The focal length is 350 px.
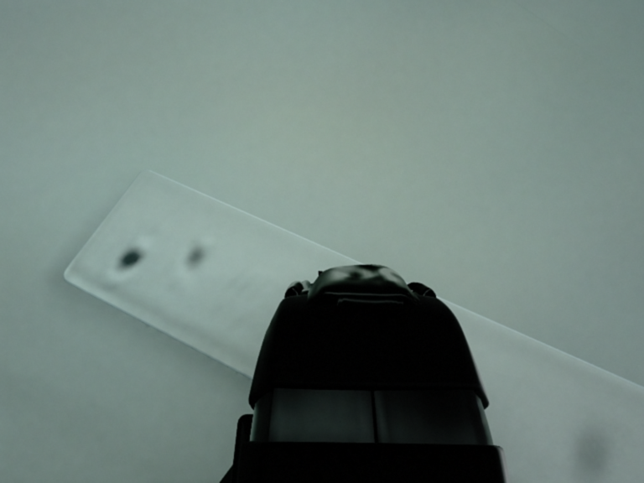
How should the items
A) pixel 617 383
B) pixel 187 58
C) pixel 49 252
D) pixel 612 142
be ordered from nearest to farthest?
1. pixel 617 383
2. pixel 49 252
3. pixel 612 142
4. pixel 187 58

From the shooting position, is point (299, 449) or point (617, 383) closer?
point (299, 449)

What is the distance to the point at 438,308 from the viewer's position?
0.071 m

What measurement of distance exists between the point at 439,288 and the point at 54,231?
0.206 metres

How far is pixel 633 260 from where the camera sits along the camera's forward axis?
0.599ft

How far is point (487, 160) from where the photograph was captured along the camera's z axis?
205mm

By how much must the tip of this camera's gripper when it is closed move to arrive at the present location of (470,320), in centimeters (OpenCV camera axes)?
(6.2, -1.6, 8.2)

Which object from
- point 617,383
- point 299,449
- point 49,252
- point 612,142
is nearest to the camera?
point 299,449

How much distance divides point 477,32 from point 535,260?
6.49 inches

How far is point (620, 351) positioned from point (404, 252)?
109 millimetres

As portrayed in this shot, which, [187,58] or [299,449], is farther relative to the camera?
[187,58]

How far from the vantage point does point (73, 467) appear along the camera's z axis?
15.1 cm

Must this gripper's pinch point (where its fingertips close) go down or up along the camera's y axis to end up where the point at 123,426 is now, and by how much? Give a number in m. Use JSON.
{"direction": "down", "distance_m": 0.027}

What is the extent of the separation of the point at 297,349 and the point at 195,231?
143 millimetres

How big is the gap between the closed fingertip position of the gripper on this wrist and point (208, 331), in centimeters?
10.4

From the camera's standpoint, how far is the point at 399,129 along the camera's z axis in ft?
0.700

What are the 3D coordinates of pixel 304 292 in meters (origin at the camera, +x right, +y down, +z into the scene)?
(-0.004, 0.012, 0.087)

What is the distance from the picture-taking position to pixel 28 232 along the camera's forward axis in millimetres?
190

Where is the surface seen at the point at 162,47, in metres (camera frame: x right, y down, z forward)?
(-0.108, -0.131, 0.239)

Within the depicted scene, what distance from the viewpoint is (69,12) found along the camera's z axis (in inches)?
9.93

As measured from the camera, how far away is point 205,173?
0.203 m

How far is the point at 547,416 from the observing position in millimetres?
155

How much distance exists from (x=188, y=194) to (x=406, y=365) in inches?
6.67

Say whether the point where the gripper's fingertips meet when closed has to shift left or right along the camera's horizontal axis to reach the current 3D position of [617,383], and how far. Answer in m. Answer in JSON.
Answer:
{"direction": "right", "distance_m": 0.124}

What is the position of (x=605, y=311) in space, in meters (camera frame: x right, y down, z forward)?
(0.139, 0.034, 0.173)

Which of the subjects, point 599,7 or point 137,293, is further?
point 599,7

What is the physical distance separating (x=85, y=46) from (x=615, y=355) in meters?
0.360
